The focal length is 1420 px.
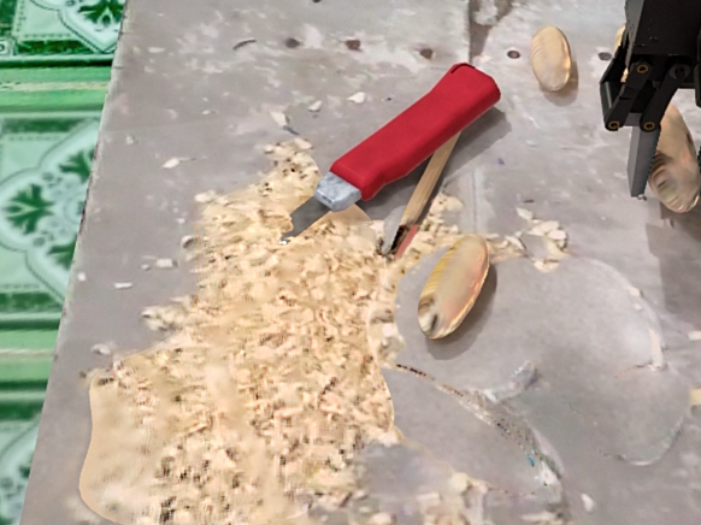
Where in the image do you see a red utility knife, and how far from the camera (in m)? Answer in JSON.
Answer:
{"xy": [431, 124], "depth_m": 0.923}

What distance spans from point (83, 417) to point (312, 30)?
35.3 centimetres

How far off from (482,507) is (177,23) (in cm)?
43.6

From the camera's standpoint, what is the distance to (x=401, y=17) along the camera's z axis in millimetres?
1026

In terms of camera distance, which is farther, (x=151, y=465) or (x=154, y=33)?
(x=154, y=33)

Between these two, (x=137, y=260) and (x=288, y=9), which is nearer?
(x=137, y=260)

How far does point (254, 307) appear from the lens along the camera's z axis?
846mm

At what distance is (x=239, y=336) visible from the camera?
2.728 ft

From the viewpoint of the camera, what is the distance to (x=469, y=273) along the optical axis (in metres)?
0.848

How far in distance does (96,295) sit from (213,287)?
2.82 inches

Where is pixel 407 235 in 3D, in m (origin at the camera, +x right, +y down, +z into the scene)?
(0.036, -0.017, 0.897)

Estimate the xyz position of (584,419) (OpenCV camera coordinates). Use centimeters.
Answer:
(13.3, 8.9, 81.5)

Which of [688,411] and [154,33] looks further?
[154,33]

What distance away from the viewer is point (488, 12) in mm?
1032

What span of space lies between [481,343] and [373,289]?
7.4 centimetres

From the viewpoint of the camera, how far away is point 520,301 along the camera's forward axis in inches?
34.10

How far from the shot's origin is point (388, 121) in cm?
96.0

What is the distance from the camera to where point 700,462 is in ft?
2.621
